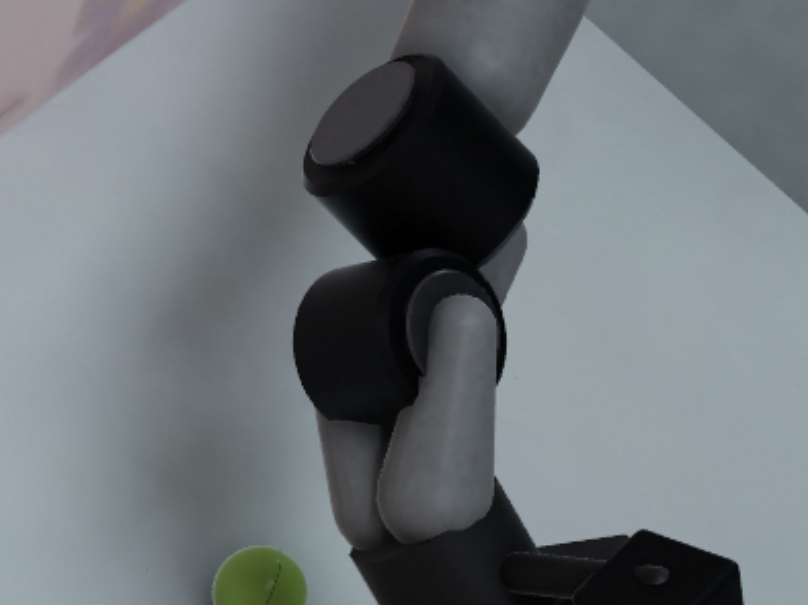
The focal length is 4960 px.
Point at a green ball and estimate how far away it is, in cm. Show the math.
Pixel: (255, 581)
Opposite edges: (213, 592), (307, 592)
Apparent size = 307 - 213 = 94 px
True size ≈ 3.4 cm
Distance from the camera = focal length · true size / apparent size = 4960 · 3.4 / 94 = 179.4 cm
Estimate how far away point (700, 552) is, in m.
1.636
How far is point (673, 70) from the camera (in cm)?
303.4
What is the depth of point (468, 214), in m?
1.675
